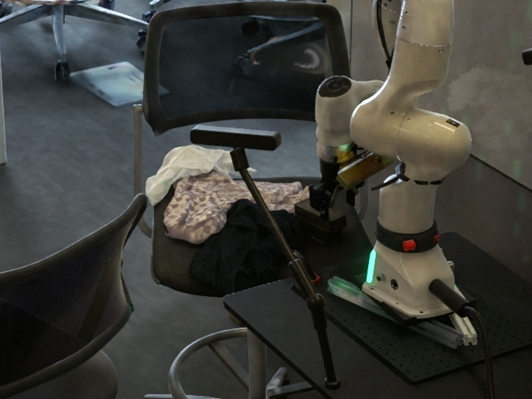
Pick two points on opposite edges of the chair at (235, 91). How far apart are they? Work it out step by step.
Real size ≈ 51.3 cm
Edges: (132, 106), (350, 75)
Apparent size = √((350 − 132)² + (106 − 75)²) = 220 px
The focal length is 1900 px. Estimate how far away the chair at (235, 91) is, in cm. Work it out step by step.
Distance = focal length × real size / apparent size = 1900 × 51.3 / 220 = 443.0 cm
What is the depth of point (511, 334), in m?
3.826
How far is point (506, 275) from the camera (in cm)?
406.0
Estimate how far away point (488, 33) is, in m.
4.131
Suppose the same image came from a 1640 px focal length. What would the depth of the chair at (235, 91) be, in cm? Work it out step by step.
Distance = focal length × real size / apparent size = 1640 × 51.3 / 220 = 382.4 cm
